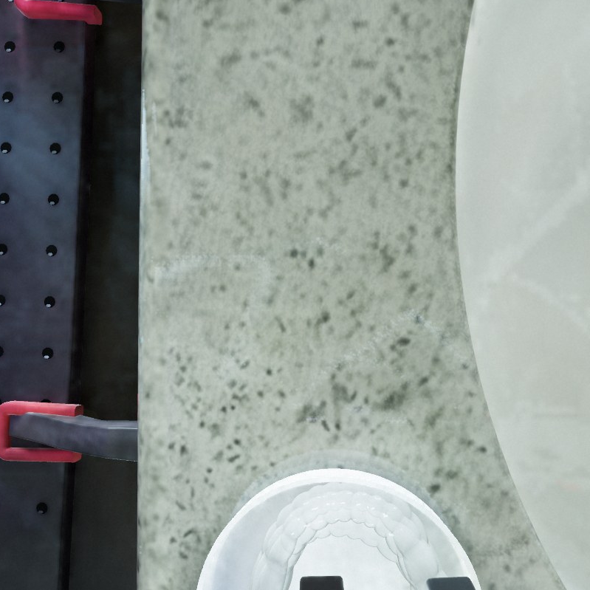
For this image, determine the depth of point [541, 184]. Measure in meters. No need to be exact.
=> ~0.29 m
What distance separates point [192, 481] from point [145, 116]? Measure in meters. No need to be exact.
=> ~0.12 m
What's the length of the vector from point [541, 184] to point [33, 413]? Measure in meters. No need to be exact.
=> ~0.27 m
